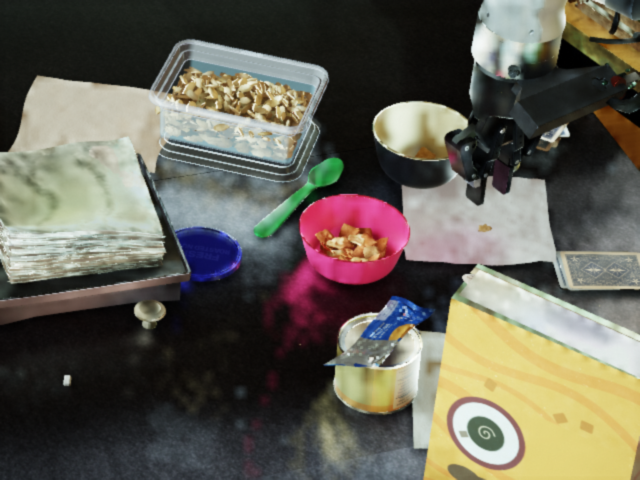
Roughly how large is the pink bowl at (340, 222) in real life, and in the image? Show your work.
Real size ≈ 11.8 cm
Opposite edges: (302, 239), (409, 239)
Size in the image = 409 - 302 = 107 px
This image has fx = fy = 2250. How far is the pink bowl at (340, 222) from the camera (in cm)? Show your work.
Depth = focal length * real size / size in the image = 2250 * 11.8 / 107 = 248.1 cm
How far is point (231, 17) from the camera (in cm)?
278.7
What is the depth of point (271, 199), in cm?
249.6
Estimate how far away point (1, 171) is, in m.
2.349
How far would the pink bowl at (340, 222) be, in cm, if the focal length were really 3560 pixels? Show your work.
Depth = focal length * real size / size in the image = 3560 * 11.8 / 107 = 392.6 cm
